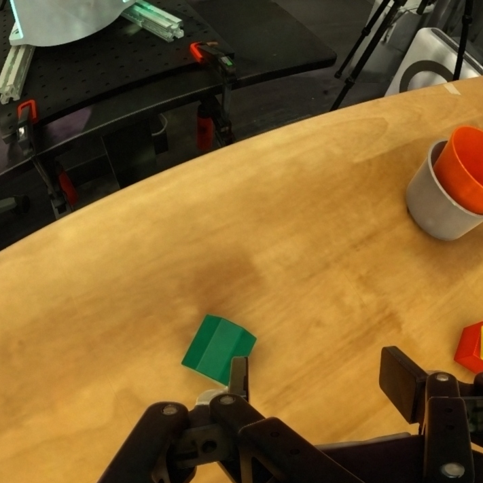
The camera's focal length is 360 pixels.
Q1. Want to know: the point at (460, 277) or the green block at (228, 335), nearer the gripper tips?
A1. The green block at (228, 335)

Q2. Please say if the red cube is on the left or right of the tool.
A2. Right

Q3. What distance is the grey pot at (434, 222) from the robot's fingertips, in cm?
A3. 20.3 cm

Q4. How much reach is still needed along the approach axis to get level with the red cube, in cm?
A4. 7.5 cm

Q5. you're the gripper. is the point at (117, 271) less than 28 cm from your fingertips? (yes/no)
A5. Yes

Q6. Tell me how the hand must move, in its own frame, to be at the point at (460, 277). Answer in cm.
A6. Right 17.1 cm, up 1.5 cm, forward 13.4 cm

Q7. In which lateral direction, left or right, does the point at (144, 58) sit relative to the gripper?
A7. Left

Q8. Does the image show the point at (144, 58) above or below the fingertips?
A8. Above

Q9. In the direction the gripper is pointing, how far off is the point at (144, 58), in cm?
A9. 26.4 cm

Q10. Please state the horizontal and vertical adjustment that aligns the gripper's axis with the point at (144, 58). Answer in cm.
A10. Left 15.9 cm, up 27.1 cm

